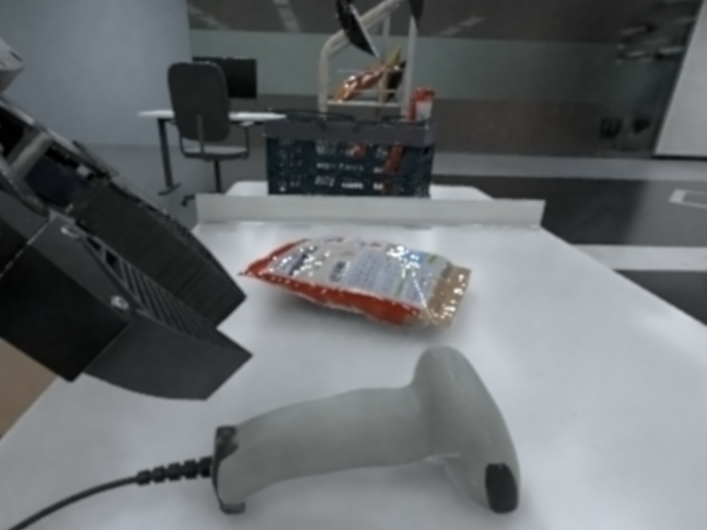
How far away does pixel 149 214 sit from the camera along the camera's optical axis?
21.4 centimetres

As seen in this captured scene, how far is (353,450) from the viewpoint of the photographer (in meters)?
0.224

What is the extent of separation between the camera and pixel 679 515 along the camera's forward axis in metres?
0.248

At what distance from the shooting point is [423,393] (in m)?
0.230

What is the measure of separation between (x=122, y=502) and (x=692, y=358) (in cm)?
47.2

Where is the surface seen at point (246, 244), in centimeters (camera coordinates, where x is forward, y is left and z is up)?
(71.3, 15.8, 2.1)

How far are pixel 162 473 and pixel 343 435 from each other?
9.1 cm

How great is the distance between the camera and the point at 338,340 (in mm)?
432

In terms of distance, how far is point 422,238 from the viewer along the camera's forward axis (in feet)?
2.588

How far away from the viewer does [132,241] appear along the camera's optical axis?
0.215 meters

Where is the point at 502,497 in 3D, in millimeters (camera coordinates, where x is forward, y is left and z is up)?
(230, -77, -121)

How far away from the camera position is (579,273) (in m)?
0.649

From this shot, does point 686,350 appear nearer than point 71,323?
No

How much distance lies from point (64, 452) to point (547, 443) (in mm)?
307

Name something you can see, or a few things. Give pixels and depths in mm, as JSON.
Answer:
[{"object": "white wire rack", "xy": [323, 72], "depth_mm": 1550}, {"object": "dark blue-grey crate", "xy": [355, 127], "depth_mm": 888}, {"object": "white divider strip", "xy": [370, 206], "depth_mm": 851}, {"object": "grey handheld barcode scanner", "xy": [457, 408], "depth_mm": 215}]

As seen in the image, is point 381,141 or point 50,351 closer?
point 50,351

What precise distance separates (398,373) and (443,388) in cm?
16.2

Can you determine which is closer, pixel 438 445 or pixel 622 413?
pixel 438 445
